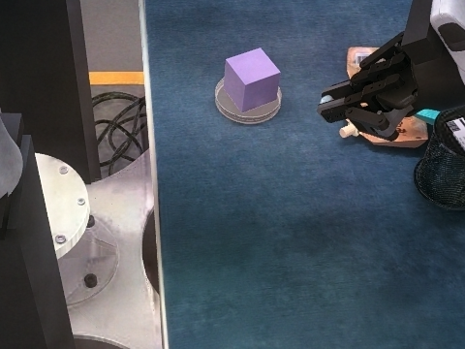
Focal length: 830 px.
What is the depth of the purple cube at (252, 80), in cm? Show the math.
True span ≈ 6.9 cm
Edge pixels: (242, 54), (262, 105)
Apparent span = √((262 - 242)² + (105 - 54)²) = 55 px
Distance from the camera = focal length · true span / apparent span = 830 · 6.9 / 55 = 104.1 cm
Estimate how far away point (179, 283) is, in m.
0.881
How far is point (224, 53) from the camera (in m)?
1.118
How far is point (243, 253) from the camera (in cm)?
91.2
